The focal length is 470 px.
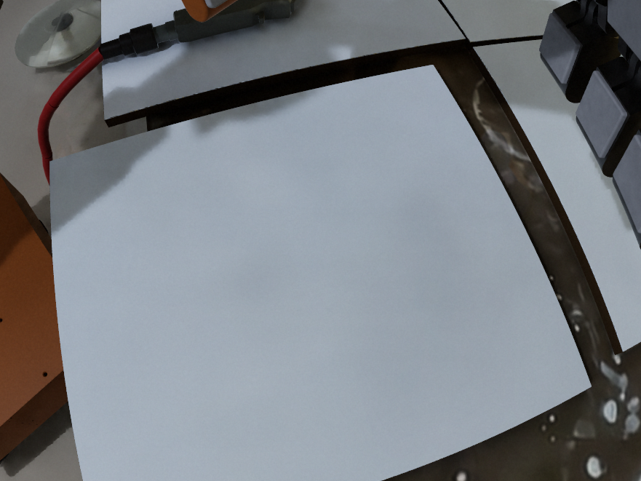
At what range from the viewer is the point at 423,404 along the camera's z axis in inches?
9.52

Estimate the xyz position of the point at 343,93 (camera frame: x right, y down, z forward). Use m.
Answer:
(0.017, -0.103, 0.323)

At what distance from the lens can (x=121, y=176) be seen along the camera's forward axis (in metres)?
0.291

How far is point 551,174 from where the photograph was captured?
0.303 m

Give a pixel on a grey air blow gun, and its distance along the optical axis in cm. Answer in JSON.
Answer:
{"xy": [253, 9], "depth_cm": 33.1}

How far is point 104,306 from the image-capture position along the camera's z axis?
0.256 meters

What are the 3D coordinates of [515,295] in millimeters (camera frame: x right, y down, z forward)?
(117, 34, 267)

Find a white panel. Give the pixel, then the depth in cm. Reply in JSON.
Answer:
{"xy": [372, 288], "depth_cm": 26.7}

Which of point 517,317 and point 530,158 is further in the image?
point 530,158

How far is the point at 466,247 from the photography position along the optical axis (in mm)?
279

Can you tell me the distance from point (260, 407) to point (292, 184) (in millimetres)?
135

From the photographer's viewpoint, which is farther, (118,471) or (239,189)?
(239,189)

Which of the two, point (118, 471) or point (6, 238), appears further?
point (6, 238)

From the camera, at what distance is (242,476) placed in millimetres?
223

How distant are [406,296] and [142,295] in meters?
0.152

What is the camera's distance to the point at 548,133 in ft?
1.039

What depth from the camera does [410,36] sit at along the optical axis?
35.0cm

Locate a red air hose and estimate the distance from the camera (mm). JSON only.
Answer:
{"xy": [44, 124], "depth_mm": 359}

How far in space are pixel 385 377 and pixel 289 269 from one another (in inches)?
3.20

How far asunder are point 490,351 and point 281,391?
119 millimetres
